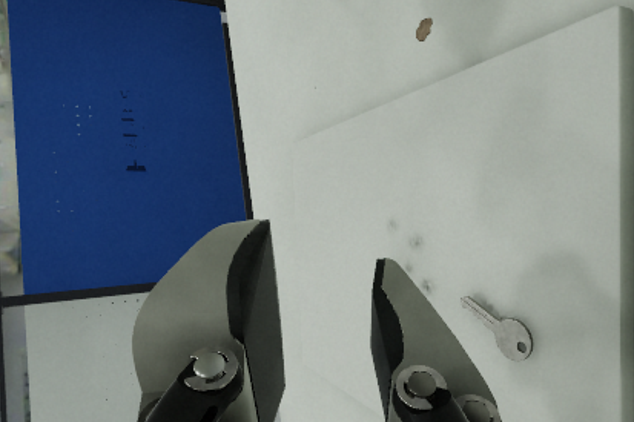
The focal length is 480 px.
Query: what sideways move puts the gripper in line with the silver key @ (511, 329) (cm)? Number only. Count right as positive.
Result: +7.6
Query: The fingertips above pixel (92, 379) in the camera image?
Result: yes
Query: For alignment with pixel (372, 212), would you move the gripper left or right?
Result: right
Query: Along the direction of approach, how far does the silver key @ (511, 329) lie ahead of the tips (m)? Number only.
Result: 0.035
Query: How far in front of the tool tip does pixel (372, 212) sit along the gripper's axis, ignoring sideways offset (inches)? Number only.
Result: 5.9
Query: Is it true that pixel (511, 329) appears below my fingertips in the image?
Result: yes
